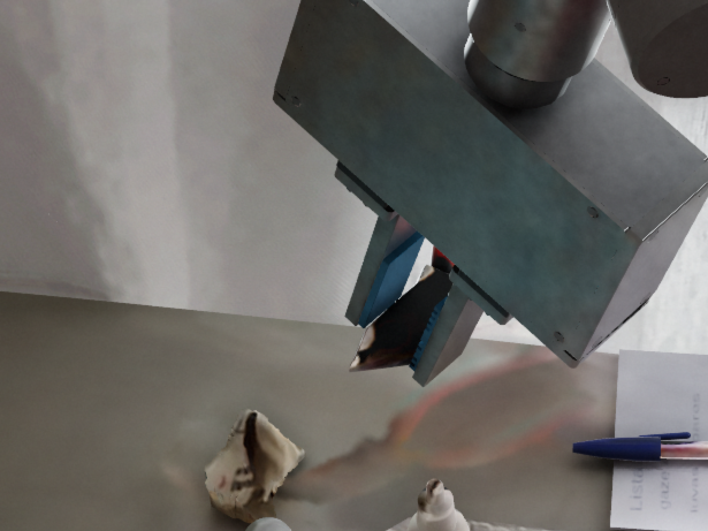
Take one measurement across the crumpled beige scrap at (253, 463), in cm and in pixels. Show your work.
Physical size ≈ 4.2 cm
Opposite edges: (228, 515), (273, 425)
Apparent size = √((273 − 228)² + (515 − 425)²) = 101 px
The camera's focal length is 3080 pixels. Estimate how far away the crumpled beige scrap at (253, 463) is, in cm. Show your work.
Distance = focal length × physical size / apparent size = 3080 × 4.2 / 101 = 128.1 cm
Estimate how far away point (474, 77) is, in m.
0.990
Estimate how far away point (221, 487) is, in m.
1.242
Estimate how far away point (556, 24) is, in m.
0.945
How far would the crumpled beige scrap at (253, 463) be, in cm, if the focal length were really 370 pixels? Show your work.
Distance = focal length × physical size / apparent size = 370 × 4.2 / 101 = 15.4 cm
